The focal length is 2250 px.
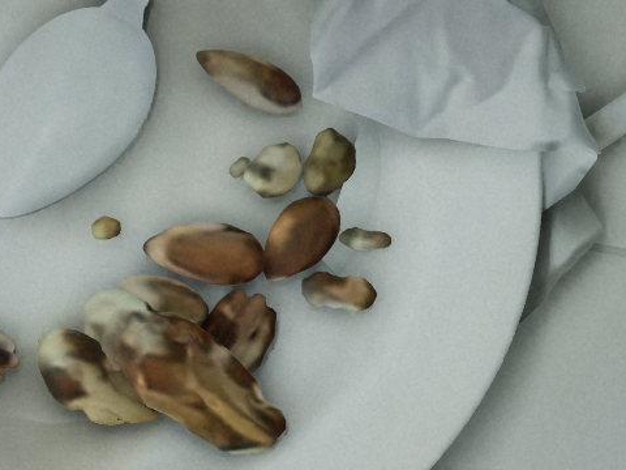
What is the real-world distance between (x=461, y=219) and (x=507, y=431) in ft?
0.163

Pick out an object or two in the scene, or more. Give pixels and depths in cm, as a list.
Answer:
- white spoon (39,157): 49.4 cm
- walnut (198,366): 47.4 cm

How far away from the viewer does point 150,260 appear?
49.5 cm

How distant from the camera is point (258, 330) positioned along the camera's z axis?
0.484 m

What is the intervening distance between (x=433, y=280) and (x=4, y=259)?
94 millimetres

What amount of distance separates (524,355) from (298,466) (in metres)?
0.070

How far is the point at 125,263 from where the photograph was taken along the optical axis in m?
0.494

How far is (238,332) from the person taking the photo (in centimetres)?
48.2

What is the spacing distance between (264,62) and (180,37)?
2.1 cm

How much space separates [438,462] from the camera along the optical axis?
19.52 inches

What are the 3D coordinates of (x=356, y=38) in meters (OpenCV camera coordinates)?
(0.009, -0.041, 0.466)

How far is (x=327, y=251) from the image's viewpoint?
495mm

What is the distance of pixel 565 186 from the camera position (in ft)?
1.616

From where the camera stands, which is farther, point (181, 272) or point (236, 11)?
point (236, 11)

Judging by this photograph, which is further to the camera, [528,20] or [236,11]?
[236,11]

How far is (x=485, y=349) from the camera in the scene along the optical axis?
0.474m

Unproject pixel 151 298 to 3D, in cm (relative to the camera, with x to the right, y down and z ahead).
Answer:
(-3.5, 1.4, 48.4)
